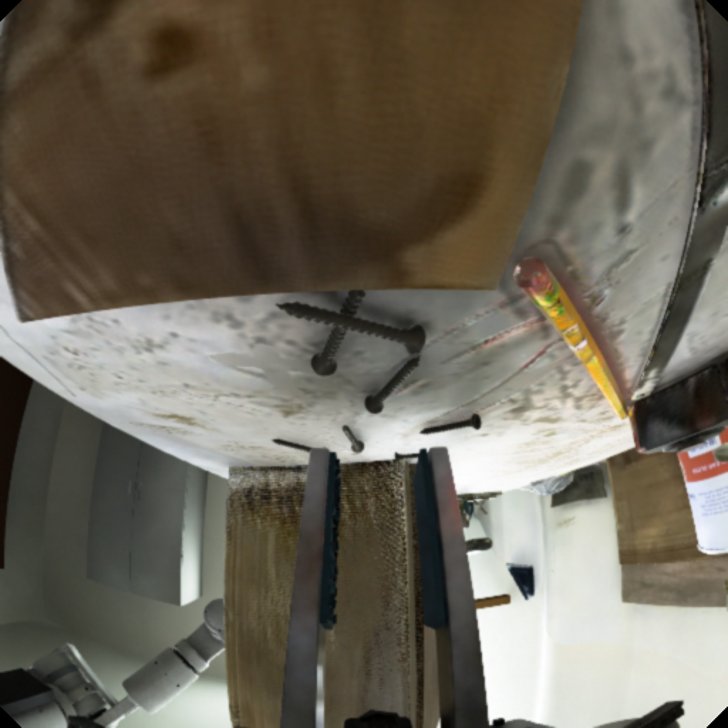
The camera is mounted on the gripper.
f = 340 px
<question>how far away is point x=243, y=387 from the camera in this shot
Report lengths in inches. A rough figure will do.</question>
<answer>5 in</answer>
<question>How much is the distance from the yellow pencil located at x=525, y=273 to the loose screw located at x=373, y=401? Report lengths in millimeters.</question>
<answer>79 mm</answer>
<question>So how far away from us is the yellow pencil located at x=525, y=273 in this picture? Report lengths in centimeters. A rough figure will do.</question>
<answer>6 cm</answer>
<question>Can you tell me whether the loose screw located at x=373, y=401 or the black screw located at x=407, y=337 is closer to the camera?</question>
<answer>the black screw</answer>
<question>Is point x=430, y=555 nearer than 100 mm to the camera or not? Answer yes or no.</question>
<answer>yes</answer>
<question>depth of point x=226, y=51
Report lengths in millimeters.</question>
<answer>18 mm</answer>
